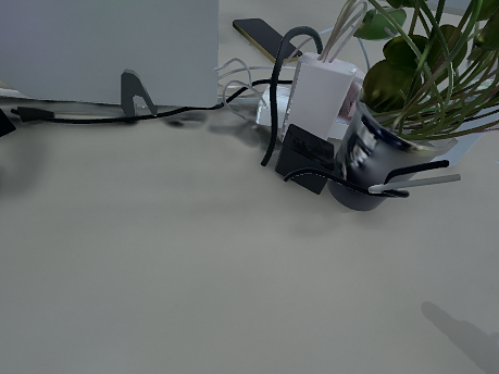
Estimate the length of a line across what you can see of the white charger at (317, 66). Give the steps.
Physical size ≈ 6.7 cm
Edge pixels: (299, 58), (352, 81)
Size in the image = √((352 - 299)² + (81 - 58)²) = 58 px
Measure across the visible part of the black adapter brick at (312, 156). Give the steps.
Physical size ≈ 6.6 cm
Edge pixels: (280, 147), (334, 163)
Size in the image = √((334 - 280)² + (163 - 147)²) = 56 px
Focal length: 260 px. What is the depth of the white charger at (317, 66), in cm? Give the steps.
Distance = focal length × physical size / size in the image = 260 × 6.7 / 58 = 30.0 cm
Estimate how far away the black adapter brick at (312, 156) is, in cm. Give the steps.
Distance = focal length × physical size / size in the image = 260 × 6.6 / 56 = 30.6 cm
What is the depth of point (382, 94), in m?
0.239
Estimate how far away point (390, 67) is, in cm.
21.7
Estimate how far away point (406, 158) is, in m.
0.241
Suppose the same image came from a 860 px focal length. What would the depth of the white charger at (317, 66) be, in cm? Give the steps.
Distance = focal length × physical size / size in the image = 860 × 6.7 / 58 = 99.3 cm
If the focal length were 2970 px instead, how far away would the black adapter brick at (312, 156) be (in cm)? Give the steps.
Distance = focal length × physical size / size in the image = 2970 × 6.6 / 56 = 350.0 cm
